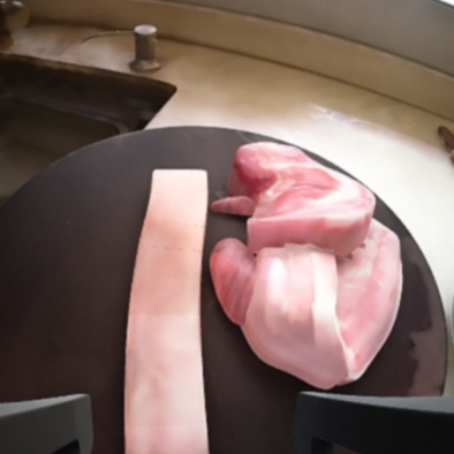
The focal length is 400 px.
What advance is still needed to bring the fingertips level with the short cylinder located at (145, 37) in inches? Leave out the unit. 14.1
Which one, up or down in the camera frame, makes the tool point straight at the short cylinder? up
What's the along-axis gap between the gripper tips and the pink raw meat located at (289, 179) in inches? Leave out the unit. 6.7
Is the pink raw meat located at (289, 179) on the gripper's right or left side? right
What direction, left or right, puts the gripper in line with the raw meat located at (299, 338)? right
